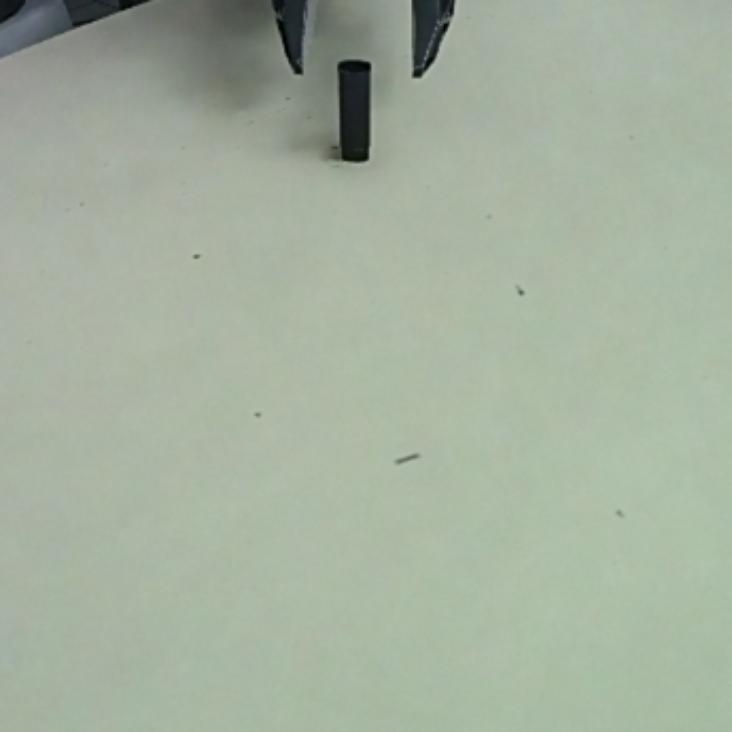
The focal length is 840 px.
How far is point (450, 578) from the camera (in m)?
0.16
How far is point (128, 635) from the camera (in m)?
0.15
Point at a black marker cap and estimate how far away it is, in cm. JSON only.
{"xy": [351, 119], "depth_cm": 26.2}
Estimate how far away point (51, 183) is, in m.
0.27
